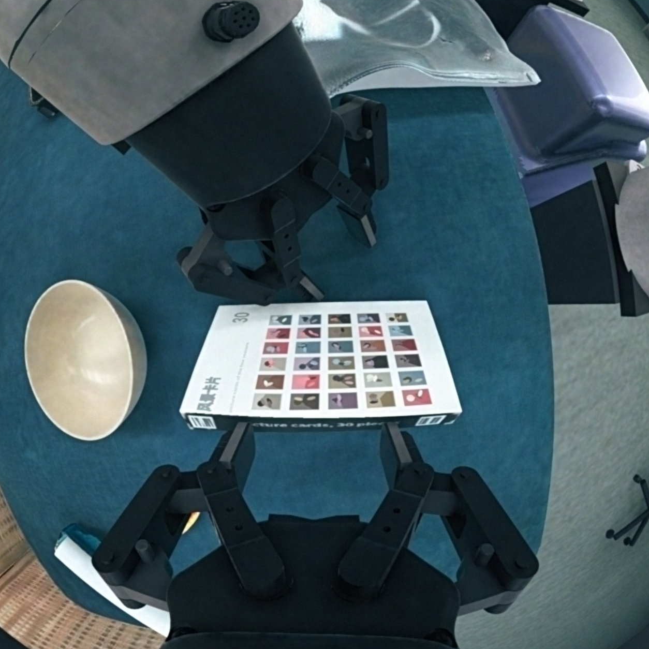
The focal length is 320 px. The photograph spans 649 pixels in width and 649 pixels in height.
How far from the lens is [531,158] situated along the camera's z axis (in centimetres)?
38.0

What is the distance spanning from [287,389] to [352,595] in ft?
0.367

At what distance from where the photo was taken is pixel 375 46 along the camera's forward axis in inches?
7.31

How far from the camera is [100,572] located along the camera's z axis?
5.7 centimetres

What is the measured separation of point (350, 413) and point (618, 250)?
0.341m

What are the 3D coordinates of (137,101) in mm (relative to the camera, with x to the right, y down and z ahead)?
(-46, -56, 56)

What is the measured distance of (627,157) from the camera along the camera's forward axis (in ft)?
0.984

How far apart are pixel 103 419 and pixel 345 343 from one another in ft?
0.665

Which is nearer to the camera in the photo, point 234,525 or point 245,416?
point 234,525

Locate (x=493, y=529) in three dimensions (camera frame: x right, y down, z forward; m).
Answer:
(0.056, 0.067, 0.079)

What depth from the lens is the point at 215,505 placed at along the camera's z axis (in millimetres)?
89

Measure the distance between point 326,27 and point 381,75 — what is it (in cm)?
6.7

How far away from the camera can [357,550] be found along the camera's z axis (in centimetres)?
7.2

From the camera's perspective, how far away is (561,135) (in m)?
0.305

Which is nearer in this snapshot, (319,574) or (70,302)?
(319,574)

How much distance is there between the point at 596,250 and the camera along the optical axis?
0.860 ft

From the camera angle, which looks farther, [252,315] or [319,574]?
[252,315]

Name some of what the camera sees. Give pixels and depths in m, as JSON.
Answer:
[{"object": "white box", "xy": [253, 345], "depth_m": 0.191}, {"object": "beige bowl", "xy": [75, 348], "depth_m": 0.224}]
